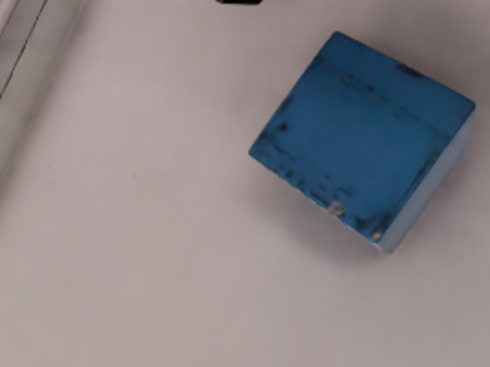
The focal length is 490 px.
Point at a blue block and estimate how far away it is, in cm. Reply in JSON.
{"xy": [381, 136], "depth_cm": 14.3}
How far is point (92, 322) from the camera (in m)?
0.218
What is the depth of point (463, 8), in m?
0.195
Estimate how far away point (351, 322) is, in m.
0.181
